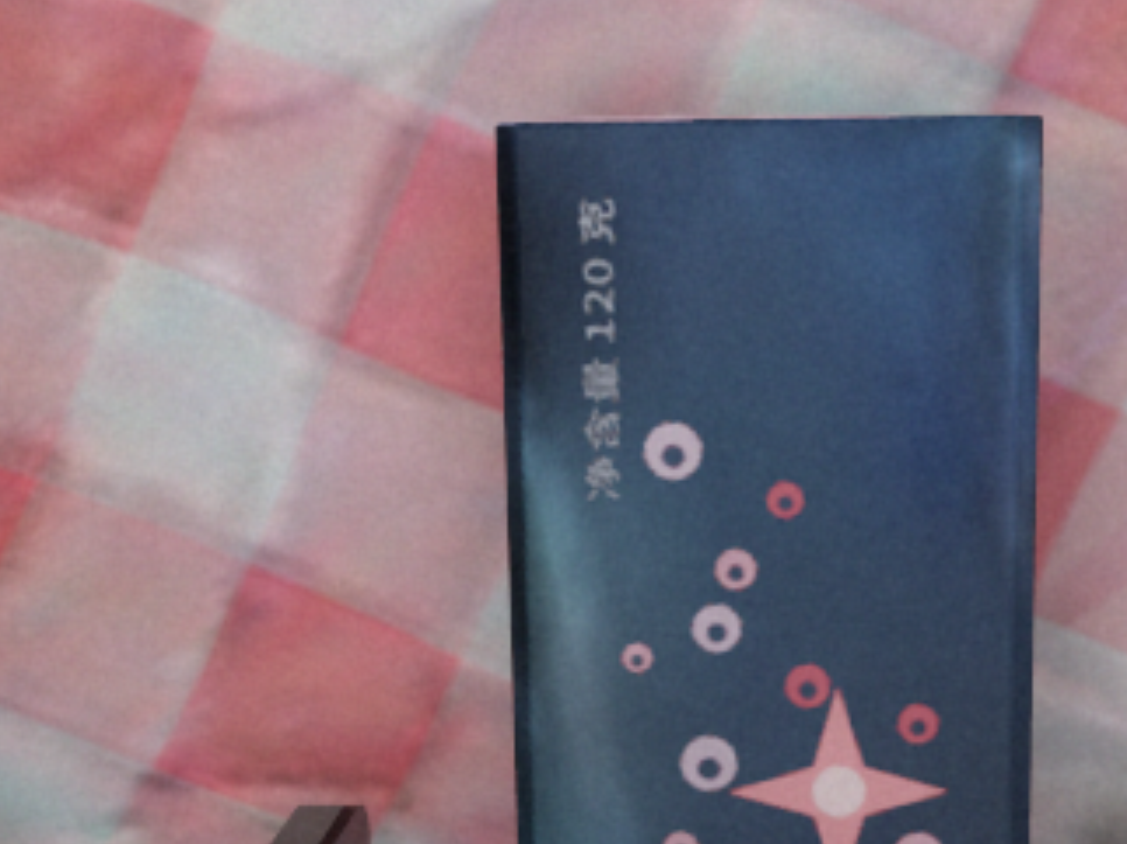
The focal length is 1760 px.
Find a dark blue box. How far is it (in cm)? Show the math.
Position in the image: (796, 576)
Endpoints: (507, 548), (1036, 548)
Apparent size = 1036 - 507 = 529 px
Actual size ~ 5.2 cm
Distance = focal length * actual size / apparent size = 1760 * 5.2 / 529 = 17.3 cm
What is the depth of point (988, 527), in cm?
17.4
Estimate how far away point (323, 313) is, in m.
0.210
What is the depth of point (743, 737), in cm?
17.7
